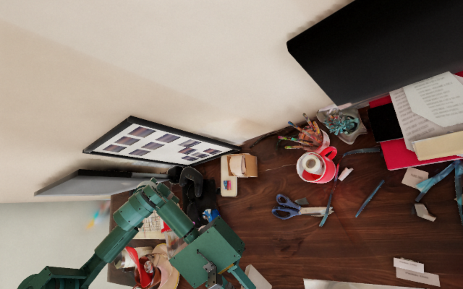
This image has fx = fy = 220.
How far does the black game controller seen at (189, 172) lie from the point of view of this shot in m? No need to be exact.
The black game controller seen at (189, 172) sits 1.02 metres from the camera.
If you measured from the camera, would the black notebook or the framed photo collage be closer?
For the black notebook versus the framed photo collage, closer to the camera is the black notebook.
From end to end, how long is the black notebook in m? No need to be exact.
Based on the photo, the length of the black notebook is estimated at 0.09 metres.
